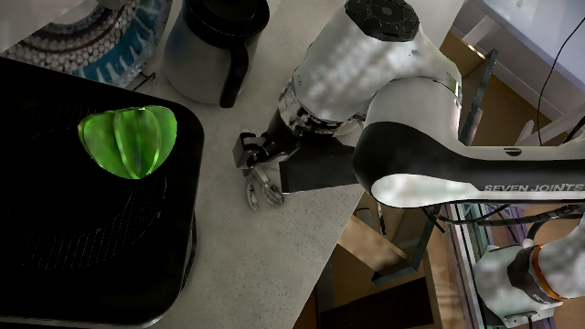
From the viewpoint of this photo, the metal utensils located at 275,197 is 72.2 centimetres away.
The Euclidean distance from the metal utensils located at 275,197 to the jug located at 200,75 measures 23.6 centimetres.
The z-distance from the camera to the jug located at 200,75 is 69.0 centimetres.
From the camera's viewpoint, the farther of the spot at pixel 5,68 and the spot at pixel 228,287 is the spot at pixel 228,287.
